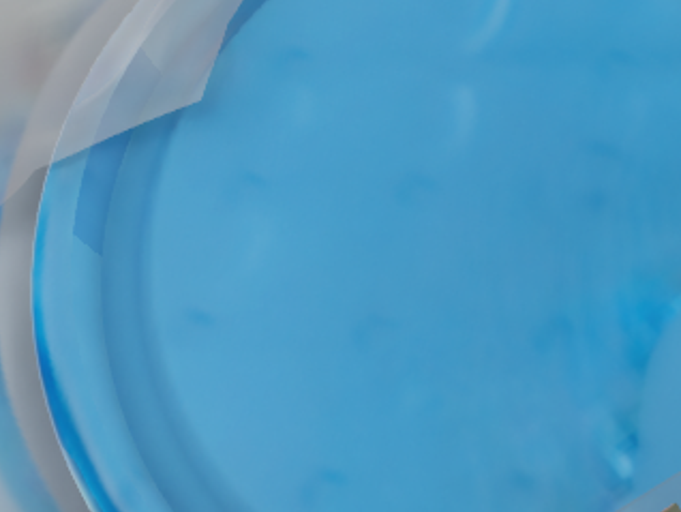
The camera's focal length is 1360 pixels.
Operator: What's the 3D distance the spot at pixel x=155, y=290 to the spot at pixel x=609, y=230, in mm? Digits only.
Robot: 133
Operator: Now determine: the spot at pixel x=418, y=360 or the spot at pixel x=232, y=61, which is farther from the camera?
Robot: spot at pixel x=232, y=61
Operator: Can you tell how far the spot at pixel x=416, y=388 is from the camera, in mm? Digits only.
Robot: 377
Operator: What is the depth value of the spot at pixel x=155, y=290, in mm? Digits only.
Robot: 405
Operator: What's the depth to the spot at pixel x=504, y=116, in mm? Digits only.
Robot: 421
